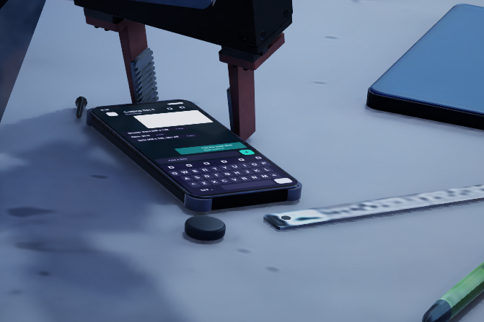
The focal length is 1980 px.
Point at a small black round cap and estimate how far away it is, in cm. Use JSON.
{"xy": [193, 225], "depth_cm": 112.9}
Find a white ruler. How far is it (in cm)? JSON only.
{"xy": [341, 209], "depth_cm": 118.7}
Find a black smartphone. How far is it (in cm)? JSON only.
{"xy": [233, 167], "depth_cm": 121.3}
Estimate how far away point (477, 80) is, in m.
1.411
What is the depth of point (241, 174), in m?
1.203
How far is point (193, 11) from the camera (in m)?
1.216
